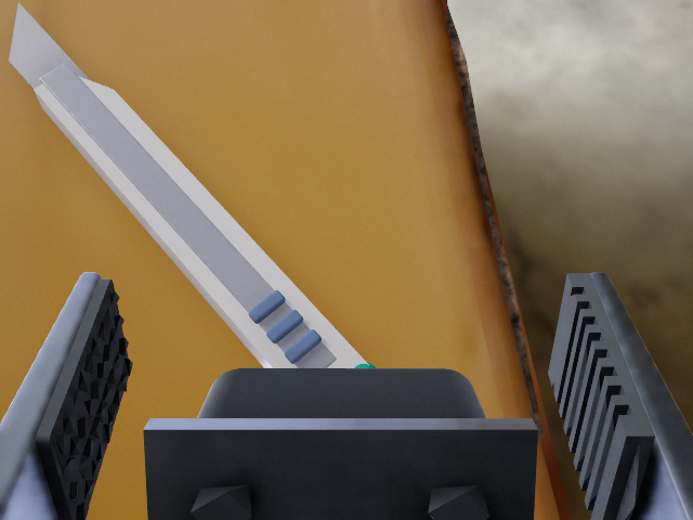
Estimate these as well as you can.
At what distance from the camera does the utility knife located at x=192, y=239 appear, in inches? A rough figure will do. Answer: About 9 inches.
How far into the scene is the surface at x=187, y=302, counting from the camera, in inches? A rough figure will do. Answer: About 9 inches.
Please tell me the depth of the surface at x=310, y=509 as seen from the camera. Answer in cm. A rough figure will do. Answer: About 6 centimetres.
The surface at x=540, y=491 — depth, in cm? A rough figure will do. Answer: About 21 centimetres.
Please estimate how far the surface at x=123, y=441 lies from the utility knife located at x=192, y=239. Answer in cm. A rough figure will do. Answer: About 5 centimetres.
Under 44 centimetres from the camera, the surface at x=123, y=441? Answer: Yep.
